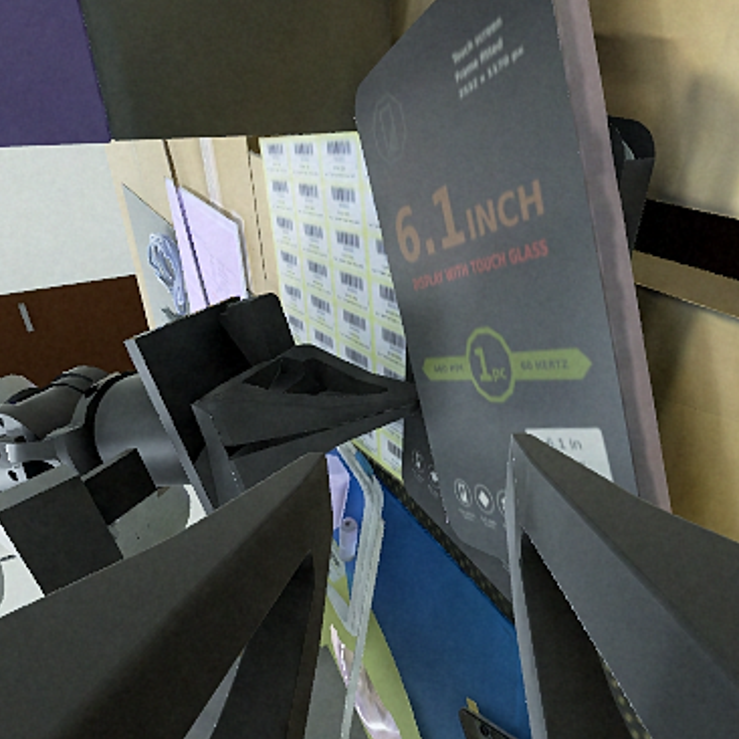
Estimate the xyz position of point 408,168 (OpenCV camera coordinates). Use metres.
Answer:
(0.014, -0.063, 0.187)

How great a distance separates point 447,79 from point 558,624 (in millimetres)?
145

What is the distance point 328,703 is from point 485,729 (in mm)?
299

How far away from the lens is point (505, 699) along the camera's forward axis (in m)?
0.254

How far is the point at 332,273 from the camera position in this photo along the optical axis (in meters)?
0.313

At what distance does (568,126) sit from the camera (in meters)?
0.128

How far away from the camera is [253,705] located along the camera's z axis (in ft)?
0.213

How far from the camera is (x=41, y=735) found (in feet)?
0.090

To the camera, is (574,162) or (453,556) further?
(453,556)

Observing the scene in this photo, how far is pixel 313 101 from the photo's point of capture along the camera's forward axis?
0.697 feet

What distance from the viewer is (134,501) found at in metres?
0.239

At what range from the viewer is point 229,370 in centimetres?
27.4

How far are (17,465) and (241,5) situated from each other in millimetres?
227

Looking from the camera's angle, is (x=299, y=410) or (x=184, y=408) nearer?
(x=299, y=410)

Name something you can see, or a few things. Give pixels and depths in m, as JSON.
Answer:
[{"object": "crumpled plastic wrapper", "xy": [380, 721], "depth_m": 0.398}, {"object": "stained paper forms", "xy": [208, 223], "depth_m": 0.495}, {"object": "plastic clamshell case", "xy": [368, 548], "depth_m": 0.334}]

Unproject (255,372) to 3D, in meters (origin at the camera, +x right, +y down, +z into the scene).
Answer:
(-0.046, 0.002, 0.249)

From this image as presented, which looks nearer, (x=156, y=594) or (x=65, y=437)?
(x=156, y=594)

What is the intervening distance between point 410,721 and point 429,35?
381 mm
